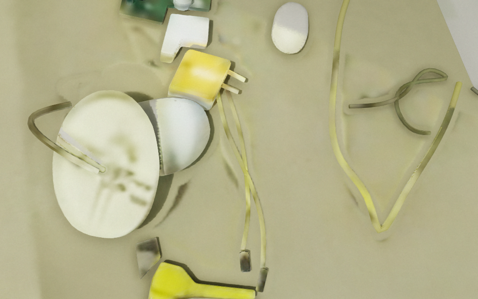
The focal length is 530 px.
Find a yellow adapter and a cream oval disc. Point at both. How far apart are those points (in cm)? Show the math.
Yellow adapter: at (192, 82), depth ≈ 55.7 cm
Cream oval disc: at (101, 177), depth ≈ 47.7 cm
Offset across the image ≈ 12.1 cm
Depth offset = 55.7 − 47.7 = 8.0 cm
Distance = √(offset across the image² + depth offset²) = √(12.1² + 8.0²) = 14.5 cm
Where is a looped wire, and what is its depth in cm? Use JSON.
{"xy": [396, 105], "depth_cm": 62.3}
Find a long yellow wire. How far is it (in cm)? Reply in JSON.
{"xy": [332, 104], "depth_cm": 60.3}
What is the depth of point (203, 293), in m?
0.490
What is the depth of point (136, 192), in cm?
48.0
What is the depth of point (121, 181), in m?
0.479
